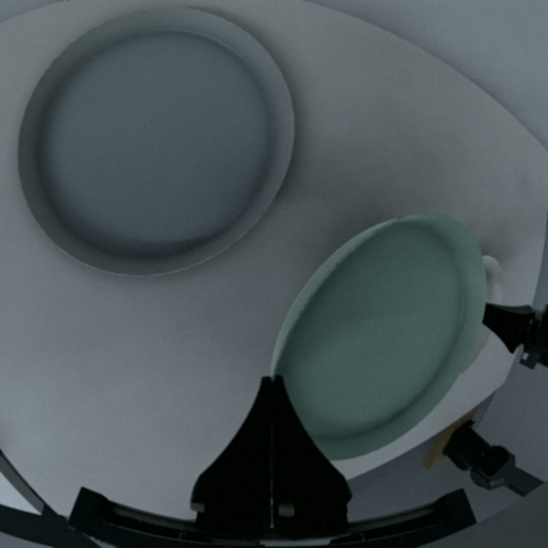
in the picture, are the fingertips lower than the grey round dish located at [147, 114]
yes
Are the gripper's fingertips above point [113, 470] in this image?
yes
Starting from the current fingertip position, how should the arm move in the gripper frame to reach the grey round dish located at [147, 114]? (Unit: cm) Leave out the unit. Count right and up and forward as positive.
(-8.2, 14.6, 8.0)
